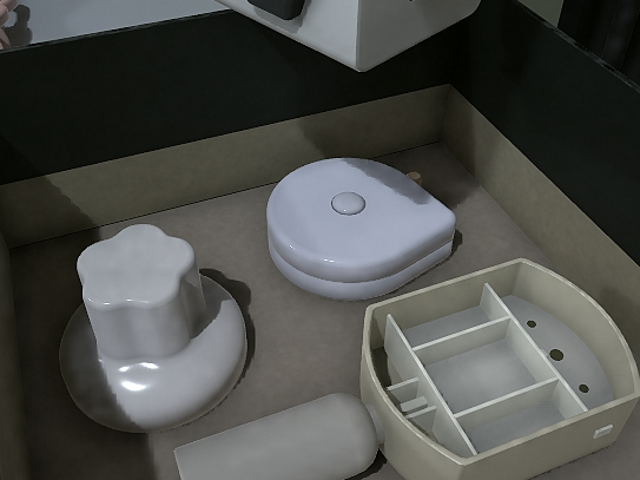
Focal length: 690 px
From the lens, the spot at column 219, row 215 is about 23cm away.
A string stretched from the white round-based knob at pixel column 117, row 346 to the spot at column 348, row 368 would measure 6cm.
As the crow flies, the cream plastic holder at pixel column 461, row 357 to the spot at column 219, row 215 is 10cm.
